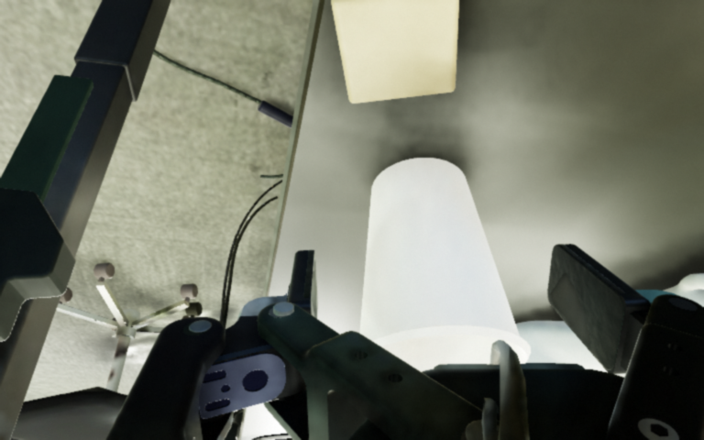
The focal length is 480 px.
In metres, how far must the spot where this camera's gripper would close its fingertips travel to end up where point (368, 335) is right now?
0.04

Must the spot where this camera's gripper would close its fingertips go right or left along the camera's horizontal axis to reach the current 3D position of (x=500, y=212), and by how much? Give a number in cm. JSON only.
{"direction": "right", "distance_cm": 3.7}

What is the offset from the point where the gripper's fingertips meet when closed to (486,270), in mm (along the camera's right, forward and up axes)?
(15, -21, 0)

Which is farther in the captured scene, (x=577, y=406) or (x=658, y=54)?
(x=658, y=54)

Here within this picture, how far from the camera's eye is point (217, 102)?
108.7 cm

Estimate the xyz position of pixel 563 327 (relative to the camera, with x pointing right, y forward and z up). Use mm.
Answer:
(117, 267, -60)

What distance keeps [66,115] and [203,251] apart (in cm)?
140.3

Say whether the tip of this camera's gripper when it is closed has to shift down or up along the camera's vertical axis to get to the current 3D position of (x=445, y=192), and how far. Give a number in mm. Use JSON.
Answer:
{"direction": "up", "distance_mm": 25}

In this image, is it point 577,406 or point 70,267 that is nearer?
point 577,406

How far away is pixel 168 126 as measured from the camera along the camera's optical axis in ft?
3.76

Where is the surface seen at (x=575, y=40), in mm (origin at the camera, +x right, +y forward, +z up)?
(65, 140, 52)

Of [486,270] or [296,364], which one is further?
[486,270]

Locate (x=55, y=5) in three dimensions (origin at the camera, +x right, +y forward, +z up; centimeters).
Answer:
(-55.1, 89.5, 39.9)

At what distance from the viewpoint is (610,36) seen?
139 mm

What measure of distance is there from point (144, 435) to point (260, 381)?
36 mm

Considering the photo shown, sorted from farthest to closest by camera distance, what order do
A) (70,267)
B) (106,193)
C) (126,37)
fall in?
1. (106,193)
2. (126,37)
3. (70,267)

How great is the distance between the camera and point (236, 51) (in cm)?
98.1

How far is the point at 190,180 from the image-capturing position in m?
1.30

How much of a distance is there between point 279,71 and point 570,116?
0.93 m

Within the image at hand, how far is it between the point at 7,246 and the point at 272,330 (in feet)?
0.49

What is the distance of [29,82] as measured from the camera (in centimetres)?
103.5

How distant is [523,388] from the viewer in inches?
2.43

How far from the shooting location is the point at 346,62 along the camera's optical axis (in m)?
0.13

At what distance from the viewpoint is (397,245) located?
0.511ft

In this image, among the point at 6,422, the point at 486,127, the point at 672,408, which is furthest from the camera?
the point at 6,422

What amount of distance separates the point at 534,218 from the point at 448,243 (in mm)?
79

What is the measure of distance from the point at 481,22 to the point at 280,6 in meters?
0.86
